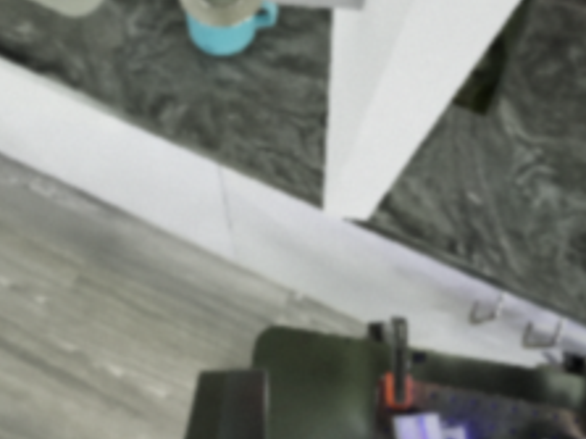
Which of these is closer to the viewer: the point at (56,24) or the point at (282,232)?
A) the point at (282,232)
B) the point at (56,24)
B
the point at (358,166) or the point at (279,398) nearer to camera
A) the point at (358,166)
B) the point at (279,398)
A
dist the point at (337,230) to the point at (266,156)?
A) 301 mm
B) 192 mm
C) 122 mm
B
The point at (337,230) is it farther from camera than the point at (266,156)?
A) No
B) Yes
B
